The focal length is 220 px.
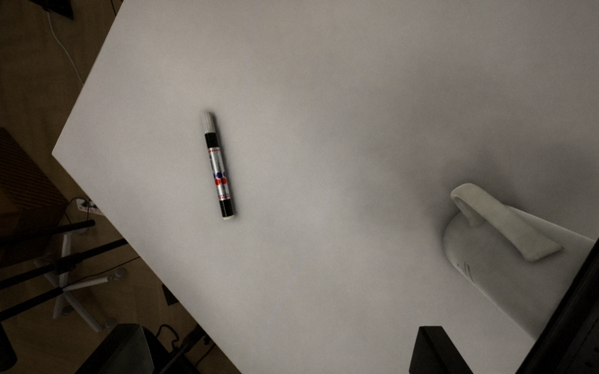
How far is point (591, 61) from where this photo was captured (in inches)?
7.56

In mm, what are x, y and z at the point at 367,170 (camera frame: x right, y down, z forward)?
(79, -19, 252)

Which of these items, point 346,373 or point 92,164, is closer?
point 346,373

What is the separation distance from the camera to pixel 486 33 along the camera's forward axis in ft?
0.68

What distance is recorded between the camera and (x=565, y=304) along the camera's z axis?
110mm

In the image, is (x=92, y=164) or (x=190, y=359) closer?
(x=92, y=164)

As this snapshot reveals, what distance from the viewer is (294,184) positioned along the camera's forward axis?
10.93 inches

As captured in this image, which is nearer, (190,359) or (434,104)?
(434,104)

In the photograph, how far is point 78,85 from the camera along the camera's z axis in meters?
1.30

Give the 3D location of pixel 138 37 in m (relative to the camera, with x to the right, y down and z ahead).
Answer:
(-0.230, -0.214, 0.310)

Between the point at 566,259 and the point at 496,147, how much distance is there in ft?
0.43

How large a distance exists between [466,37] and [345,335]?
36.5 cm

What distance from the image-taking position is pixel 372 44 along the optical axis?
0.769ft

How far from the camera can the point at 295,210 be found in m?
0.28

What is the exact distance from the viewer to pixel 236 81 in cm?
28.0

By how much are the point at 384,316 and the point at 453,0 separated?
0.35m

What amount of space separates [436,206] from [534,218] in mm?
75
